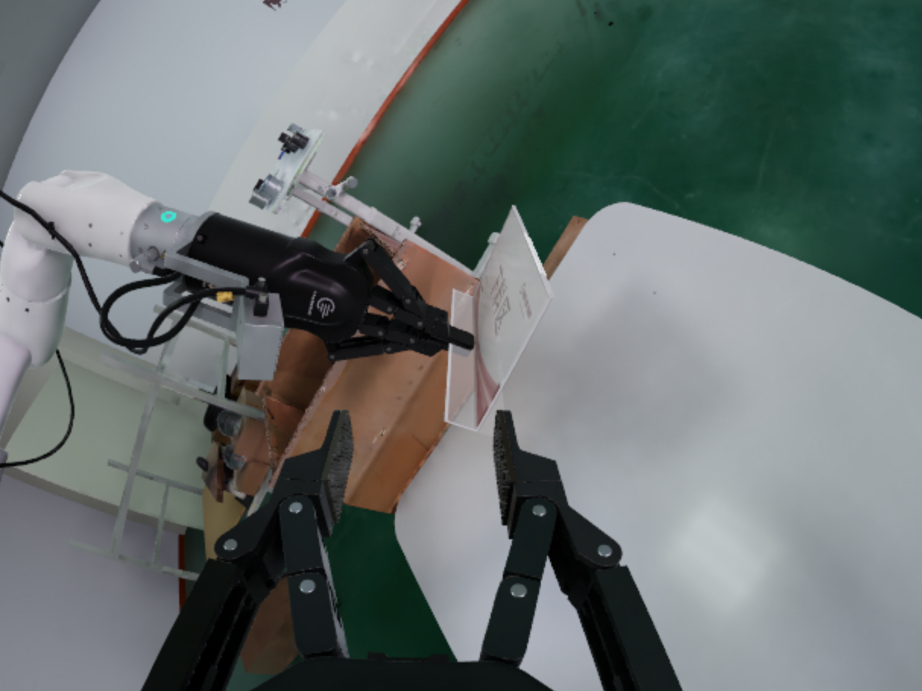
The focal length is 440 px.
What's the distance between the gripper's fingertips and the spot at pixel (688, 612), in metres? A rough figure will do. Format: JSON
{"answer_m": 0.33}
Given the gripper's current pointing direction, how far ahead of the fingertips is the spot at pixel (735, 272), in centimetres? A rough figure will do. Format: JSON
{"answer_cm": 24}
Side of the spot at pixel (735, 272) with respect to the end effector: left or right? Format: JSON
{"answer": "right"}
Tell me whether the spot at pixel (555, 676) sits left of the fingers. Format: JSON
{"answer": false}
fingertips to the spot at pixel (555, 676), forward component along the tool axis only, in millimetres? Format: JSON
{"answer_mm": 16}
